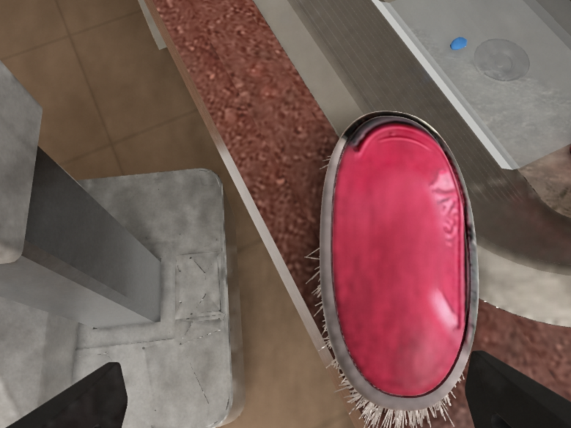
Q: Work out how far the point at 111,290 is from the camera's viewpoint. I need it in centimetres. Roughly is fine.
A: That's 61 cm.
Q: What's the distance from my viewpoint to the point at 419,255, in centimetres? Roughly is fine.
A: 18 cm or so.
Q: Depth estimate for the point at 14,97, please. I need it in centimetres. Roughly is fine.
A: Depth: 39 cm.
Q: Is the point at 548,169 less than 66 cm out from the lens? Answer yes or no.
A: Yes.
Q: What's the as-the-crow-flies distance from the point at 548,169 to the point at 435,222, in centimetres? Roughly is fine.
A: Around 38 cm.
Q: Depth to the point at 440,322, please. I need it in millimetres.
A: 171 mm, roughly.
